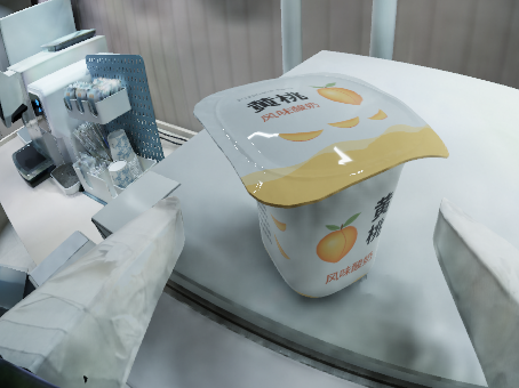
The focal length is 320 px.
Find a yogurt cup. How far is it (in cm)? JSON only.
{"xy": [292, 156], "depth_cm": 7.4}
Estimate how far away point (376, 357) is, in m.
0.09
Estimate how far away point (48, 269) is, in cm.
10.9
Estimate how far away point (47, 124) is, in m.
0.71
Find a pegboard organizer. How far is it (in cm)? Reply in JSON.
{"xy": [109, 107], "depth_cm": 65.3}
